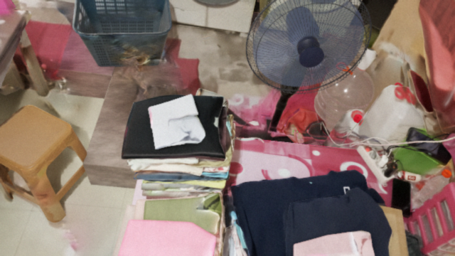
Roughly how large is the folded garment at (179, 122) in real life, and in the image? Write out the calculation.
Actual size ≈ 15.4 cm
Opposite edges: (152, 131), (198, 117)
Size in the image = √((198 − 152)² + (131 − 117)²) = 48 px
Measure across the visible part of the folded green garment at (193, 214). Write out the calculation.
Actual size ≈ 23.3 cm
Opposite edges: (143, 214), (221, 214)
Size in the image = 221 − 143 = 78 px
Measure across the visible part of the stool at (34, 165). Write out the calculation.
Actual size ≈ 43.1 cm
Opposite edges: (20, 194), (59, 118)
Size in the image = √((59 − 20)² + (194 − 118)²) = 85 px
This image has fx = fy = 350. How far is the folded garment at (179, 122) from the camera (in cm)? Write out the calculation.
Depth = focal length × actual size / size in the image = 350 × 15.4 / 48 = 112.3 cm
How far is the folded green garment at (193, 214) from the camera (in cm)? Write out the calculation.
Depth = focal length × actual size / size in the image = 350 × 23.3 / 78 = 104.6 cm
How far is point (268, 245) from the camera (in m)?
1.20
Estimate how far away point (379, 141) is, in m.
1.52
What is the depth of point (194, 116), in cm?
112.3
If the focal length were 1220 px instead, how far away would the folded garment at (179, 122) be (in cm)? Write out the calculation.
Depth = focal length × actual size / size in the image = 1220 × 15.4 / 48 = 391.4 cm
